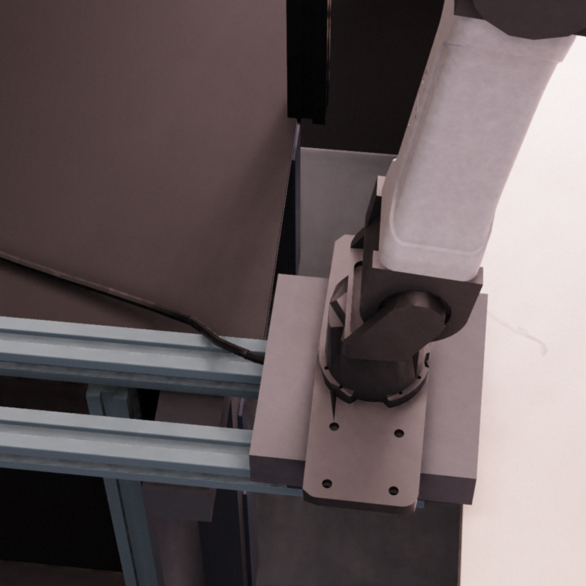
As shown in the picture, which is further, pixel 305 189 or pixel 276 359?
pixel 305 189

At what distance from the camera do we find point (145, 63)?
4.115 feet

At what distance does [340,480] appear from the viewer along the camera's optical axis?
3.067 feet

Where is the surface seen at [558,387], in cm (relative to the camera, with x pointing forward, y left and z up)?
(105.8, -18.0, -6.4)

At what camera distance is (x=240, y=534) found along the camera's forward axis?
134.9cm

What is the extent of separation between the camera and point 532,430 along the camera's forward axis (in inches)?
40.87

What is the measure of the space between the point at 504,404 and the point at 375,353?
0.180 m

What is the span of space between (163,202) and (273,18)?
0.212 metres

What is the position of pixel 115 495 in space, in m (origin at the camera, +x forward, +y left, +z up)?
(1.232, 0.141, -0.160)

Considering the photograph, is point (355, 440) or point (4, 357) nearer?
point (355, 440)

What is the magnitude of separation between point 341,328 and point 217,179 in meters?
0.287

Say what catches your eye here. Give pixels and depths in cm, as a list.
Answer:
- black wire [170, 312]: 109.2 cm

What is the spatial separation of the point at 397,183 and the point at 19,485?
68.8 cm

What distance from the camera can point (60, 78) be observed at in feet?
4.083

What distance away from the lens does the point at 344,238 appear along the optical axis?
41.05 inches

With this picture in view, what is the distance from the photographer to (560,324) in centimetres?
108.8

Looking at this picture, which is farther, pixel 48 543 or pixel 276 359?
pixel 48 543

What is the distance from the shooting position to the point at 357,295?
0.931m
